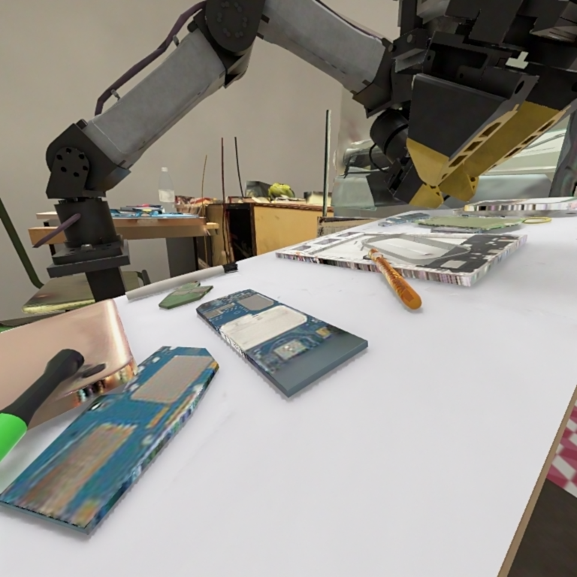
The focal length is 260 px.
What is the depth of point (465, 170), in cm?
23.6
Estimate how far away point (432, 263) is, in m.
0.194
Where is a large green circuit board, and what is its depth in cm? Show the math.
Pixel: (475, 221)
Endpoints: (415, 220), (518, 224)
Apparent size = sqrt((518 - 415)**2 + (224 - 220)**2) = 103 px
Real size ~ 12.4 cm
Depth = focal length * real size / apparent size = 260 * 12.4 / 103 = 31.3 cm
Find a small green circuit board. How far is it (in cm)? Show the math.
Pixel: (172, 301)
Endpoints: (160, 302), (213, 285)
Apparent size = sqrt((213 - 160)**2 + (302 - 285)**2) = 56 px
Real size ~ 4.7 cm
Depth = focal length * real size / apparent size = 260 * 4.7 / 56 = 21.8 cm
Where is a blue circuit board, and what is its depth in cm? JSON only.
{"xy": [246, 314], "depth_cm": 16.6}
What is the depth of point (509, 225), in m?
0.265
